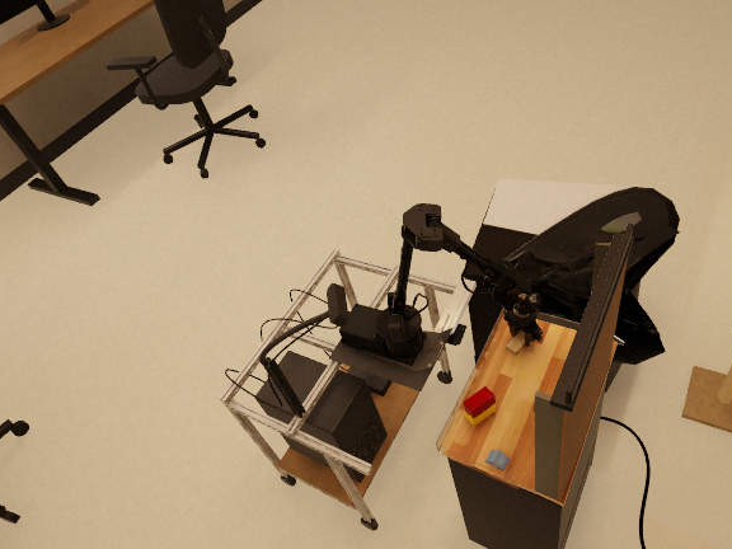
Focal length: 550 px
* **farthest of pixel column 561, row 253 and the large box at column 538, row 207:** The large box at column 538, row 207.
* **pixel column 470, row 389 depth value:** 1.21 m.
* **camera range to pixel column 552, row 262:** 1.38 m.
